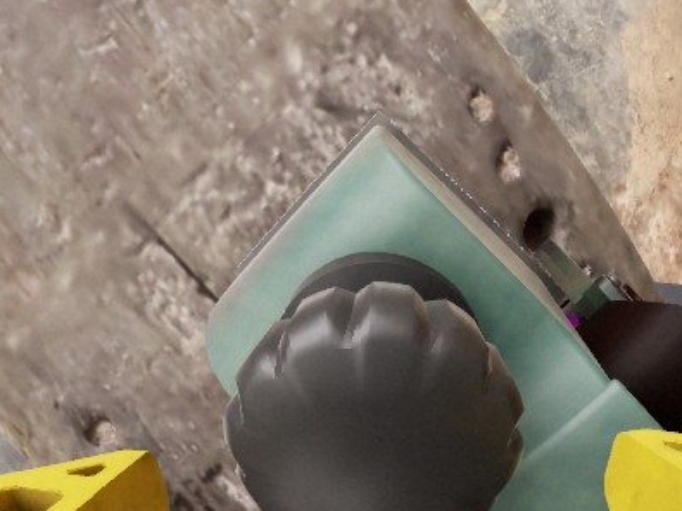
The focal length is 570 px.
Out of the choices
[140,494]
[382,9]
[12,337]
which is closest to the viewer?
[140,494]

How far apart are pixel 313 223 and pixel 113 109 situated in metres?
0.102

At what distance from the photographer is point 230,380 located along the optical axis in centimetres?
14.6

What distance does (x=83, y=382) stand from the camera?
0.634 feet

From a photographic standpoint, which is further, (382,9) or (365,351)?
(382,9)

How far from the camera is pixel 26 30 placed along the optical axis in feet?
0.598

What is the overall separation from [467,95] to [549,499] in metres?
0.168

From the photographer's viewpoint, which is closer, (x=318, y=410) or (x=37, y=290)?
(x=318, y=410)

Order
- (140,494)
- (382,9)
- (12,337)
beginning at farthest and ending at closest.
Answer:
1. (382,9)
2. (12,337)
3. (140,494)

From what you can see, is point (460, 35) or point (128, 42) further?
point (460, 35)

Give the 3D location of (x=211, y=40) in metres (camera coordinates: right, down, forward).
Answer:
(-0.050, -0.081, 0.201)

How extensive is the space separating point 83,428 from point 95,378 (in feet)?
0.068

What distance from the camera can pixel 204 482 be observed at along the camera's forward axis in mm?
207

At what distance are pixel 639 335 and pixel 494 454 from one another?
0.186ft

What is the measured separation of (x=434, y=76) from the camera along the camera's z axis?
225mm

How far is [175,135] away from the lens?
199 mm

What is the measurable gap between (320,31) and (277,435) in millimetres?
169

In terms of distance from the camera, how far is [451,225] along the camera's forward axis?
0.412ft

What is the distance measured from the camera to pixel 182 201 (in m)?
0.201

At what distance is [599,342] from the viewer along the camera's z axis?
13.0 centimetres

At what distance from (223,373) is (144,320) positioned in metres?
0.066

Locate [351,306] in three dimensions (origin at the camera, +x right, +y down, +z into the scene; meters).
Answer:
(0.002, 0.009, 0.098)

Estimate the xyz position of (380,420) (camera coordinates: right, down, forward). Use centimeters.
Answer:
(0.6, 2.6, 8.7)
